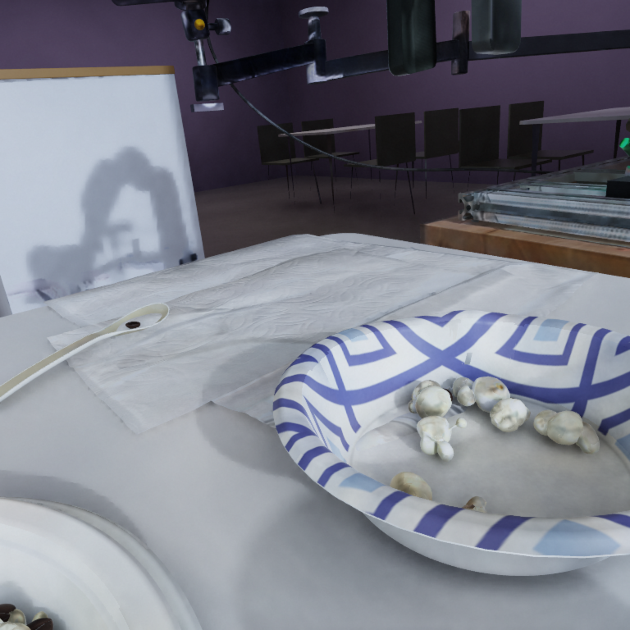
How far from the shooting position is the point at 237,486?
0.202 meters

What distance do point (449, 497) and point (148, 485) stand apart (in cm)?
11.5

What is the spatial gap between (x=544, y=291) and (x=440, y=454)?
0.214 metres

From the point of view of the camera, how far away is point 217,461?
0.716 ft

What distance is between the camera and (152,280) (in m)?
0.474

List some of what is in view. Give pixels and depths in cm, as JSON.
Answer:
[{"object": "cream spoon", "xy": [34, 372], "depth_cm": 29.5}, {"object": "popcorn", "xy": [430, 433], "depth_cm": 20.1}]

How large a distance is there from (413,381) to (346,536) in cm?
8.9

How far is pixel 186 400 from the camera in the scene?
262 millimetres

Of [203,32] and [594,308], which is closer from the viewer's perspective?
[594,308]

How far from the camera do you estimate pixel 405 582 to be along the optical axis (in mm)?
154

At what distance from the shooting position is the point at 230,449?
226mm

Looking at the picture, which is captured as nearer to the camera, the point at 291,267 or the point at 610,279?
the point at 610,279

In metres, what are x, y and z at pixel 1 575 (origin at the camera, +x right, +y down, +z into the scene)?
(-0.096, 0.079, 0.160)

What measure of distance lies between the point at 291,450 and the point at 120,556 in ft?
0.178

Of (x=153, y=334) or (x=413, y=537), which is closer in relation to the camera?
(x=413, y=537)

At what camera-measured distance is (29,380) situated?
0.291 metres

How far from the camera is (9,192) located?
1.808m

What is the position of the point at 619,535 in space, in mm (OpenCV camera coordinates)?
(67, 49, 116)
